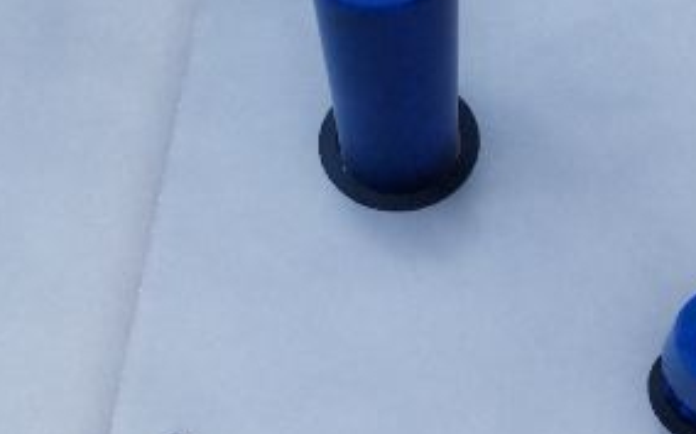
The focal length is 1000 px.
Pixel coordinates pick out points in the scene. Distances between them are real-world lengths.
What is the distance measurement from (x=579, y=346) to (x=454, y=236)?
0.020 m

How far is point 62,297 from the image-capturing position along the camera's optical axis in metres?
0.145

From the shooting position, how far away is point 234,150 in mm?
143

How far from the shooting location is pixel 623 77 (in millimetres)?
143

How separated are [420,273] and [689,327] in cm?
3.5

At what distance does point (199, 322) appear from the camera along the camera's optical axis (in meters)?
0.132

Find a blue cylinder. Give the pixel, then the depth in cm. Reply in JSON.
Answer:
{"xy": [405, 126], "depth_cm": 12.3}

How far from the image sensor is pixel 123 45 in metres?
0.164

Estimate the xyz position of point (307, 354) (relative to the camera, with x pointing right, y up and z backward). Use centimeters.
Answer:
(-0.5, -1.7, -12.9)

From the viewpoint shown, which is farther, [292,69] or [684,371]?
[292,69]

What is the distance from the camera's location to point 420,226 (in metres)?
0.136

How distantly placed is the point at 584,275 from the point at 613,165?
1.6cm

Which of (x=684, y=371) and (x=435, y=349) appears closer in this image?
(x=684, y=371)

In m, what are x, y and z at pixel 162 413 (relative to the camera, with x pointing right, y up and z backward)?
(-0.023, -0.025, -0.127)

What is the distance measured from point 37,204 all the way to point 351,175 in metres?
0.050

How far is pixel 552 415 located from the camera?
124mm

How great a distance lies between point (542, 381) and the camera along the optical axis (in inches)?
4.94
